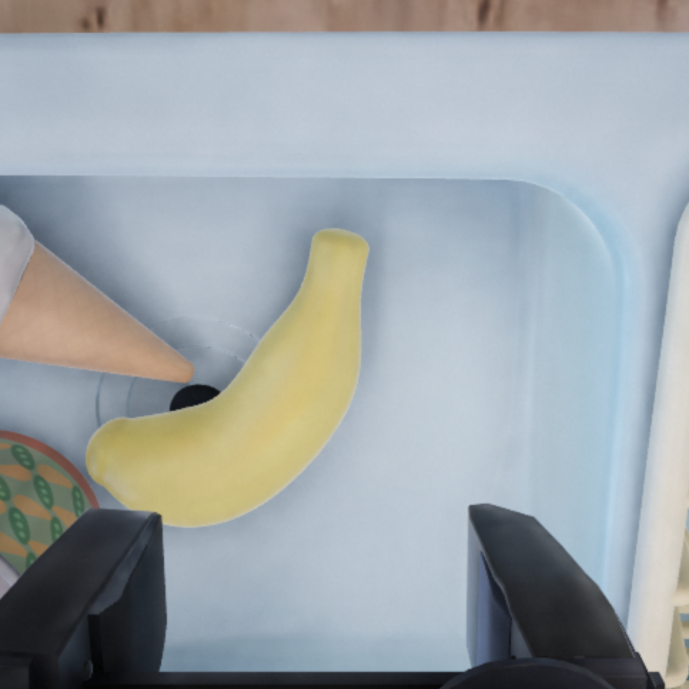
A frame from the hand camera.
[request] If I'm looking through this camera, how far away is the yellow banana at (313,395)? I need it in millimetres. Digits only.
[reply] 245
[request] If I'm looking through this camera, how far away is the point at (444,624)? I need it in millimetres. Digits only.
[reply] 297
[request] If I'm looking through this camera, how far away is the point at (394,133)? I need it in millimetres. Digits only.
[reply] 196
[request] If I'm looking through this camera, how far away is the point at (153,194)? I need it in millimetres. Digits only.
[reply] 258
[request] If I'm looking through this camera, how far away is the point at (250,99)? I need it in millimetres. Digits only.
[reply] 195
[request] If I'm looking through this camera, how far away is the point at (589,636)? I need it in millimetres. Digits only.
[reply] 126
